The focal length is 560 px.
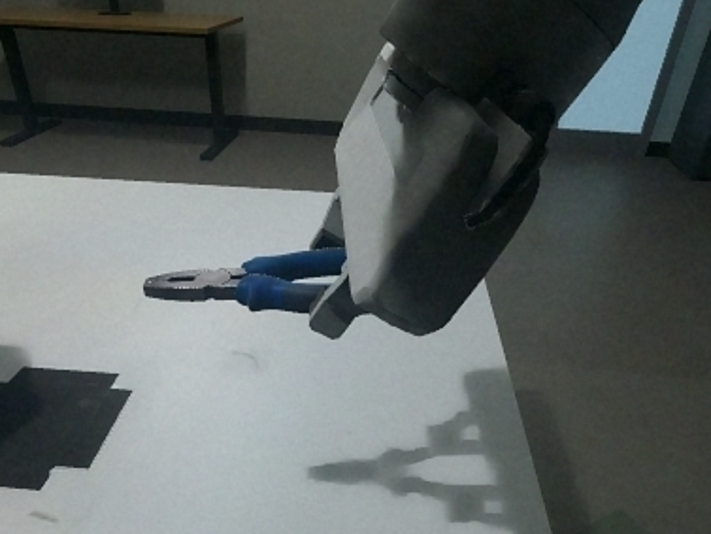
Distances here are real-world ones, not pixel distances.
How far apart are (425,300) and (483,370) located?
0.380 meters

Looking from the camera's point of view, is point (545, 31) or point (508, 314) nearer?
point (545, 31)

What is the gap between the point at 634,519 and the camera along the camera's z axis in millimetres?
1276

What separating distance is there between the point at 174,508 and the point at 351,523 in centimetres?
13.0

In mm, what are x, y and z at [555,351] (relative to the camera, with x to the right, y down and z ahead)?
(662, 289, 1862)

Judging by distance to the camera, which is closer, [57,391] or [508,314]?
[57,391]

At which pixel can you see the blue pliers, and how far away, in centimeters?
(249, 282), 28.8 centimeters

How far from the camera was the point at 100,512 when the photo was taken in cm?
38.3

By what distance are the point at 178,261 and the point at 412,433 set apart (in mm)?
408

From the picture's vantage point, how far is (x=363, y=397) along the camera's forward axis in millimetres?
508

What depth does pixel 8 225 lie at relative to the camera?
802 millimetres

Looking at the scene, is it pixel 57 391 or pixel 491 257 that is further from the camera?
pixel 57 391

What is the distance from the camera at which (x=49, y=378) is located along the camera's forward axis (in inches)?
20.08

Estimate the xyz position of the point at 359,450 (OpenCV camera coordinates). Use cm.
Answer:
(0.3, 15.2, 45.0)

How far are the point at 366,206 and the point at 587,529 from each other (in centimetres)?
129.6

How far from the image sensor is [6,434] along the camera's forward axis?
1.458ft

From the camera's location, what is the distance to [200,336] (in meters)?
0.581

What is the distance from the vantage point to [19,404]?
18.77 inches
